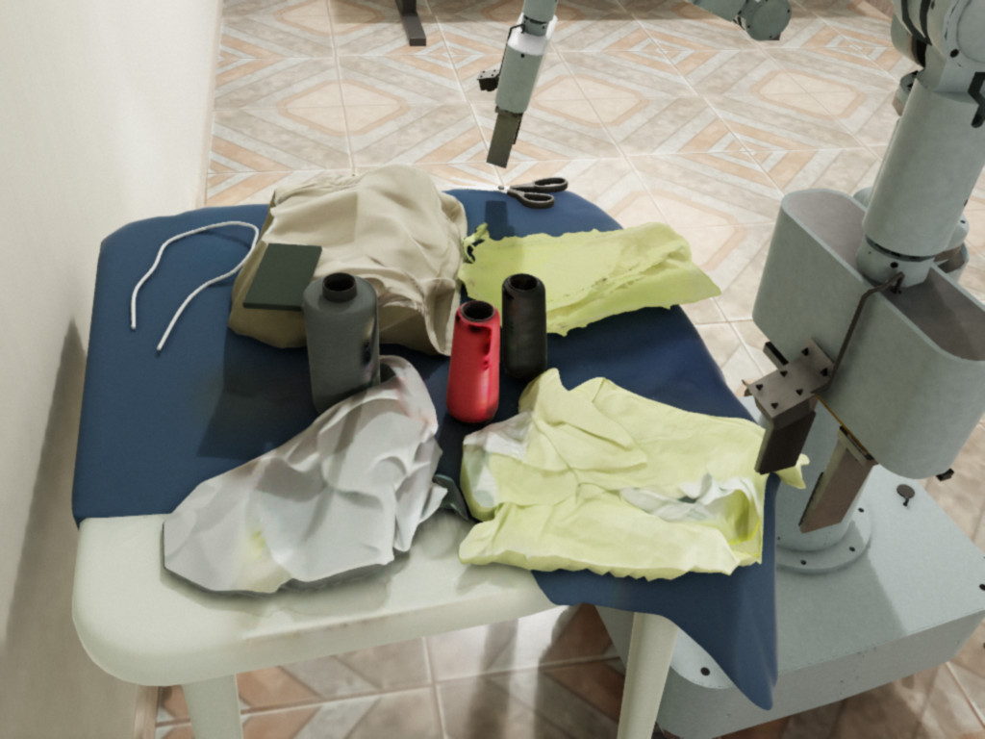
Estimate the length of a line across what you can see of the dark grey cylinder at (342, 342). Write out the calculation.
Real size: about 7.1 cm
Opposite edges: (307, 346), (378, 338)
Size in the image = sqrt((378 - 307)^2 + (346 - 338)^2) = 71 px
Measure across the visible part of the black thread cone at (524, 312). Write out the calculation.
Real size: about 12.8 cm
Opposite edges: (524, 273), (524, 383)
Size in the image = 383 - 273 = 110 px
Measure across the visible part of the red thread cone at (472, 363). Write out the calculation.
Real size: about 5.0 cm
Opposite edges: (450, 363), (499, 364)
Size in the image = sqrt((499 - 450)^2 + (364 - 363)^2) = 49 px
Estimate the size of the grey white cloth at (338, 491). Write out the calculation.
Real size: about 27.7 cm
Opposite edges: (200, 591), (437, 421)
Size in the image = sqrt((437 - 200)^2 + (591 - 421)^2) = 292 px
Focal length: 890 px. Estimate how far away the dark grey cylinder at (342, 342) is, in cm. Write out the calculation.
Depth = focal length * real size / size in the image = 890 * 7.1 / 71 = 89.0 cm
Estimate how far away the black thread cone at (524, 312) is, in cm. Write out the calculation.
Depth = focal length * real size / size in the image = 890 * 12.8 / 110 = 103.6 cm
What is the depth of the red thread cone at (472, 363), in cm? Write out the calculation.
Depth = focal length * real size / size in the image = 890 * 5.0 / 49 = 90.8 cm
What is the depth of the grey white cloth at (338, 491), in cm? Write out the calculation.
Depth = focal length * real size / size in the image = 890 * 27.7 / 292 = 84.4 cm
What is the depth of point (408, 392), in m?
0.92
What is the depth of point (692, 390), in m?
1.02
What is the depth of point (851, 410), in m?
0.48
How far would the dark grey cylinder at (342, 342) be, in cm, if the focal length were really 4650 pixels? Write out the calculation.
Depth = focal length * real size / size in the image = 4650 * 7.1 / 71 = 465.0 cm
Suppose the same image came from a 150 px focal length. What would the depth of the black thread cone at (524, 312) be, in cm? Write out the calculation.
Depth = focal length * real size / size in the image = 150 * 12.8 / 110 = 17.5 cm
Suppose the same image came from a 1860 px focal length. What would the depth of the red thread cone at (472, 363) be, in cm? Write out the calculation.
Depth = focal length * real size / size in the image = 1860 * 5.0 / 49 = 189.8 cm
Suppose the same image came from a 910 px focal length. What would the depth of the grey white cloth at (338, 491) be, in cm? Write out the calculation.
Depth = focal length * real size / size in the image = 910 * 27.7 / 292 = 86.3 cm
